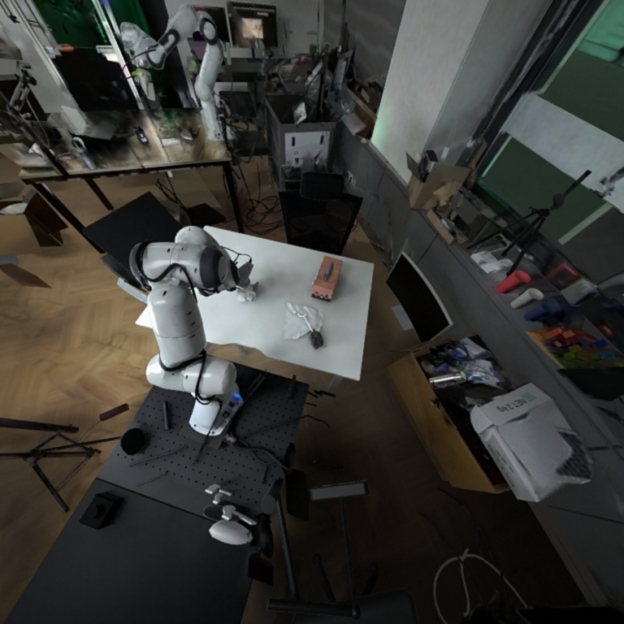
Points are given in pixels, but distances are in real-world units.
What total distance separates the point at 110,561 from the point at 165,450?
0.322 metres

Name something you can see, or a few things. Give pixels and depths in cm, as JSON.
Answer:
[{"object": "pink tissue box", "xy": [318, 292], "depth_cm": 131.6}, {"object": "white tissue", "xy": [292, 322], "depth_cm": 128.2}]

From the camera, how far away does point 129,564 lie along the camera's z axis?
0.760 meters

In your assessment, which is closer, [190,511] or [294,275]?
[190,511]

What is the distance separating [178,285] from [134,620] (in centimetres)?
103.3

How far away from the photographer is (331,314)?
1327 mm

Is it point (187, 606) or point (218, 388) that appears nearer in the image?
point (218, 388)

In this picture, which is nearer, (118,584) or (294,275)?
(118,584)

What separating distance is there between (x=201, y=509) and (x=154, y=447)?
0.984ft

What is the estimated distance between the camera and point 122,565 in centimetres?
75.8

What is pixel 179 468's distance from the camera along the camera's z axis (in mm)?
893

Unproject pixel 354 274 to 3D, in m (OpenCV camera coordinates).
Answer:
(0.275, -0.244, 1.495)

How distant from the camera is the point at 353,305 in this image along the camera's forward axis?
137.3 centimetres

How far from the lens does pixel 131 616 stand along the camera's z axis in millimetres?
705

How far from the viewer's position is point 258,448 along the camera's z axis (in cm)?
92.3

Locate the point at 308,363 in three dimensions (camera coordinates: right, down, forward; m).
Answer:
(-0.018, 0.261, 1.171)

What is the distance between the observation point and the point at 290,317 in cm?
129.6

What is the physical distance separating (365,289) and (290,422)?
2.847 ft
